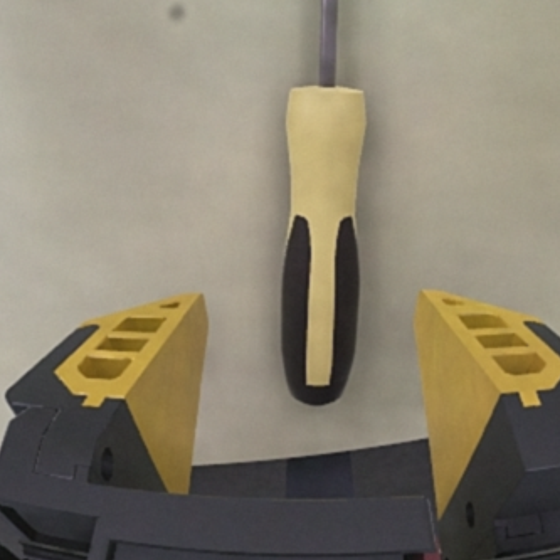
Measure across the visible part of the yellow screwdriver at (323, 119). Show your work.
Physical size ~ 2.3 cm
Edges: (286, 119), (366, 121)
Apparent size = sqrt((366 - 286)**2 + (121 - 119)**2) = 80 px
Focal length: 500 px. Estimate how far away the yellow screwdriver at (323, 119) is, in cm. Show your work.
Depth = focal length * physical size / apparent size = 500 * 2.3 / 80 = 14.4 cm
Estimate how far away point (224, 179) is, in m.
0.16
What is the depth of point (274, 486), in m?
1.26
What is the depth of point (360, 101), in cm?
13.6
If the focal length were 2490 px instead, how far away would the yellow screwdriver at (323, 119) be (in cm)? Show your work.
Depth = focal length * physical size / apparent size = 2490 * 2.3 / 80 = 71.6 cm
